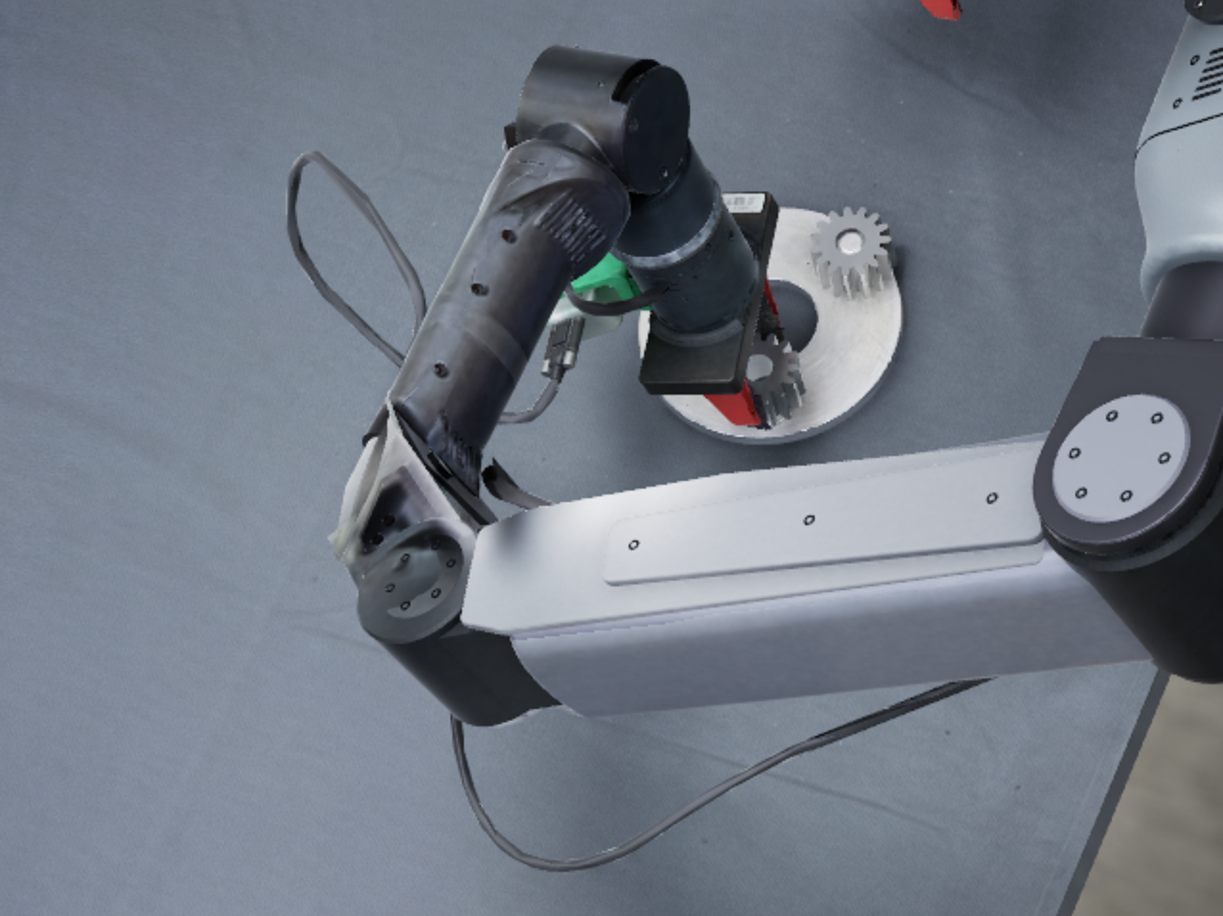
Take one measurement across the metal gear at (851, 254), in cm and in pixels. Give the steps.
Real span ≈ 4.2 cm
Opposite edges: (812, 264), (892, 244)
Apparent span = sqrt((892 - 812)^2 + (264 - 244)^2) = 82 px
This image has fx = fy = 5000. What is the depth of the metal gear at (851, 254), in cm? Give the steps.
Depth = focal length * real span / apparent span = 5000 * 4.2 / 82 = 256.1 cm
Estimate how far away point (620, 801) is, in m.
2.48
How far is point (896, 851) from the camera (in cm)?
244.3
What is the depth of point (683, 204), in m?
2.36
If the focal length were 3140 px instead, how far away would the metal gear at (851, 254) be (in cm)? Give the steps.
Depth = focal length * real span / apparent span = 3140 * 4.2 / 82 = 160.8 cm
